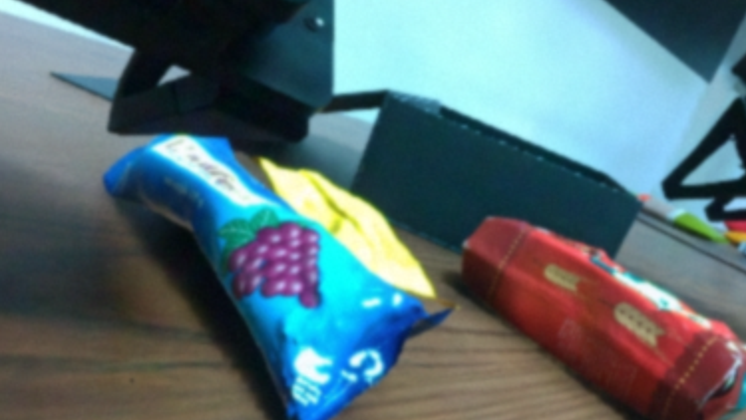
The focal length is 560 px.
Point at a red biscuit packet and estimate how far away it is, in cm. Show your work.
Location: (635, 343)
Opposite edges: (467, 239), (745, 406)
Size in the image = sqrt((745 - 467)**2 + (406 - 239)**2) = 324 px
True size ~ 14.9 cm
Distance from the camera = focal length * true size / size in the image = 560 * 14.9 / 324 = 25.8 cm
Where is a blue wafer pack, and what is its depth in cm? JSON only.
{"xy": [327, 295], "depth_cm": 15.6}
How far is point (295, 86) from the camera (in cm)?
11.3
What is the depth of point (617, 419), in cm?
24.2
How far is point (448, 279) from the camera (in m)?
0.327
